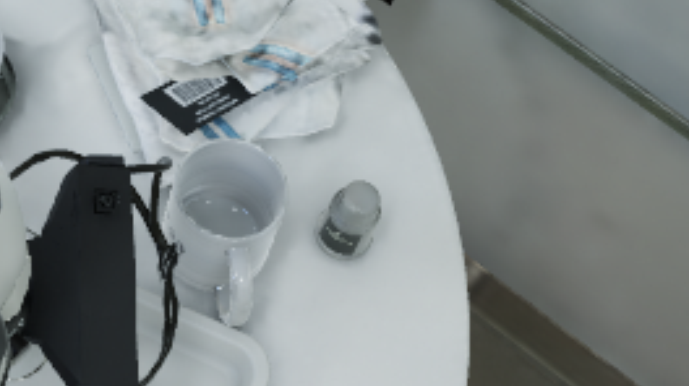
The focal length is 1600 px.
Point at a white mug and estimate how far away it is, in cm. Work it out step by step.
Pixel: (220, 241)
Edges: (167, 207), (270, 244)
Span in the image = √((270 − 167)² + (244 − 207)²) = 109 px
Actual span ≈ 7.7 cm
Distance = focal length × actual span ÷ span in the image = 1600 × 7.7 ÷ 109 = 113.0 cm
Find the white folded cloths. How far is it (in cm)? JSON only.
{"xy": [223, 16], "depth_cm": 122.9}
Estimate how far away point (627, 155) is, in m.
1.622
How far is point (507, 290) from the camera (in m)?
1.943
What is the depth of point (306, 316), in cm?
118.7
